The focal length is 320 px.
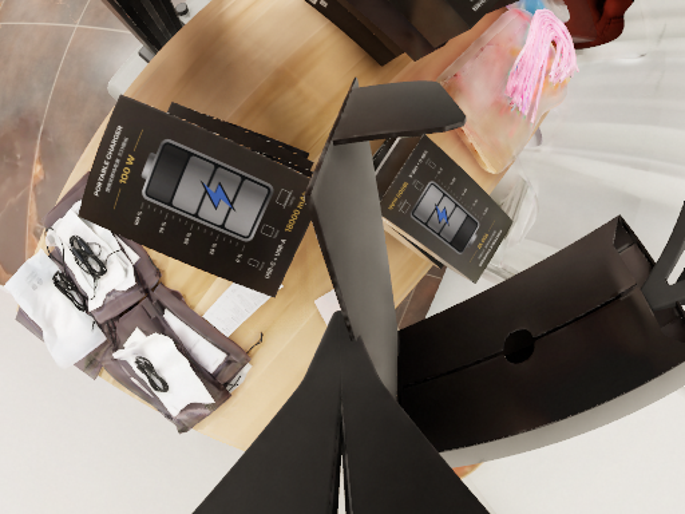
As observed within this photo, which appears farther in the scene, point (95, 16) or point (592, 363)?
point (95, 16)

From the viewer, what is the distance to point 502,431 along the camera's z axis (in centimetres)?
12.7

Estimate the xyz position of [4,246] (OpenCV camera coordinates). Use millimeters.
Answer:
(-1524, -45, 833)

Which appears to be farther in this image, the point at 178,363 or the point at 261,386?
the point at 261,386

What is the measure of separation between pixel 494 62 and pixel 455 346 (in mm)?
518

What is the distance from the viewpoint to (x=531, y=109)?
19.66 inches

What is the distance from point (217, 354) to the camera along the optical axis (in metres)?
0.489

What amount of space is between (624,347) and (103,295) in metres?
0.589

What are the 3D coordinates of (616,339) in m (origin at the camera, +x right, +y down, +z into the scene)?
(0.131, 0.039, 0.108)

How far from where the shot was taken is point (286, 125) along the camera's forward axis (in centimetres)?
43.9

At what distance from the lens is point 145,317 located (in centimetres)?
43.6

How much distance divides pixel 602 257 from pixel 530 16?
0.578 meters

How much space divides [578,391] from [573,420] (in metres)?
0.017

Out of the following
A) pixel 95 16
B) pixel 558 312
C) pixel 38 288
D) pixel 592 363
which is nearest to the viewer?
pixel 592 363

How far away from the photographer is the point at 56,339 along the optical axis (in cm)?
35.7

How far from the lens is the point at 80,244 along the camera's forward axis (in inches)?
14.33

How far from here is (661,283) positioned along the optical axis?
0.325 ft
